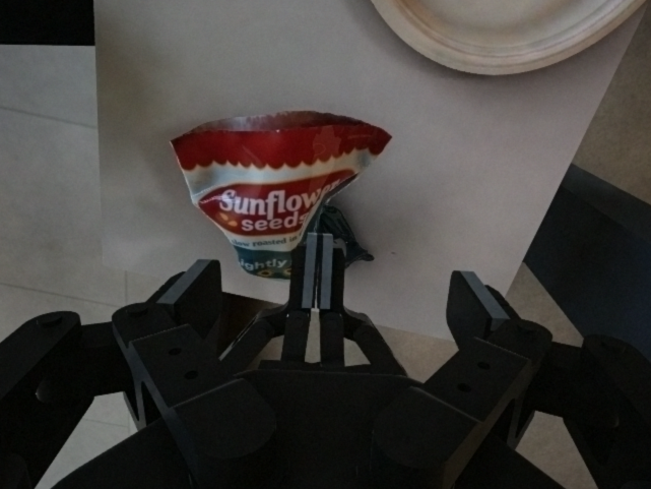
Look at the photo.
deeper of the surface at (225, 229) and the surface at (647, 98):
surface at (647, 98)
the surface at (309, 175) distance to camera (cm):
25.1
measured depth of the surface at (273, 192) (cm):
25.1
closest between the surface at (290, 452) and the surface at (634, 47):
surface at (290, 452)
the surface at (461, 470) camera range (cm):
6.1
